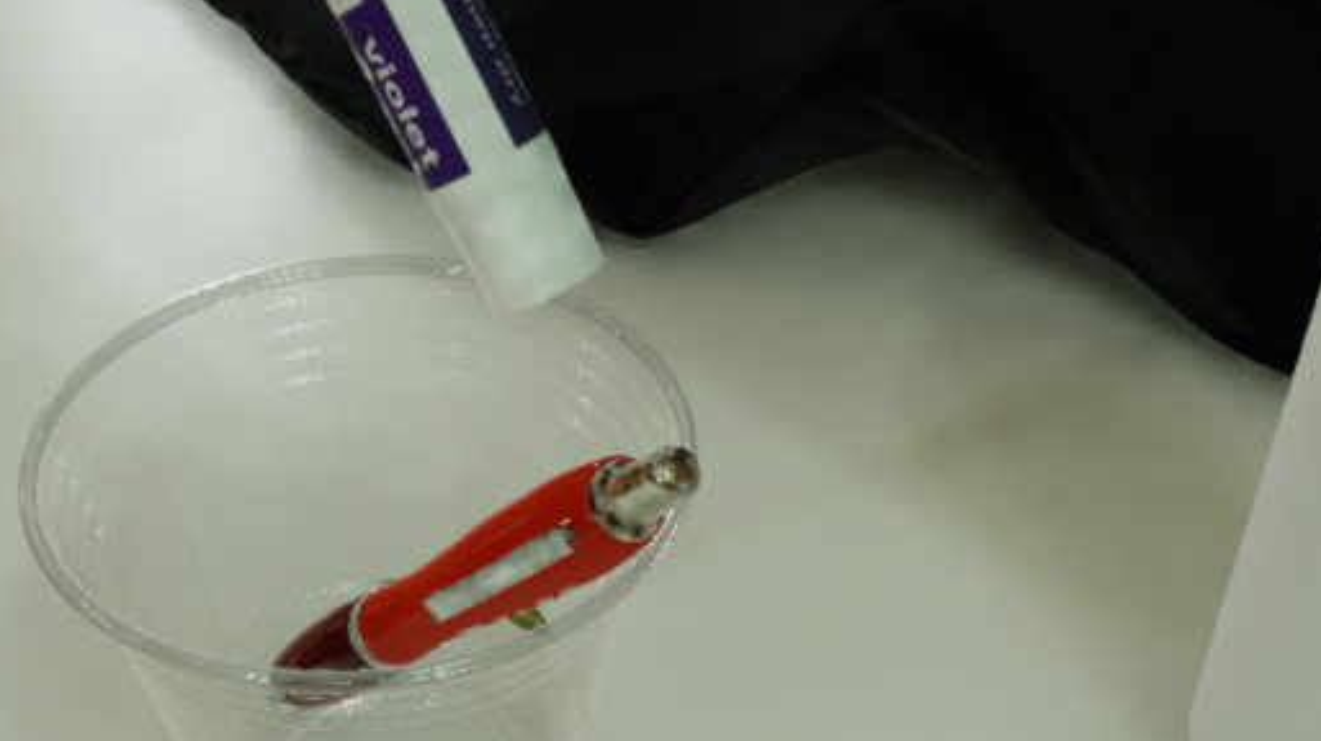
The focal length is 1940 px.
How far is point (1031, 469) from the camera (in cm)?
38.6
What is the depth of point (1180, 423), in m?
0.397
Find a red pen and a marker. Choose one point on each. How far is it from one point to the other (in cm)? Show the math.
Red pen: pixel (611, 497), depth ~ 21.9 cm
Marker: pixel (511, 212), depth ~ 23.5 cm
Offset across the image ~ 3.8 cm
Depth offset = 23.5 - 21.9 = 1.6 cm
Straight-line distance = sqrt(offset across the image**2 + depth offset**2) = sqrt(3.8**2 + 1.6**2) = 4.1 cm
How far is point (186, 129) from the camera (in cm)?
48.2
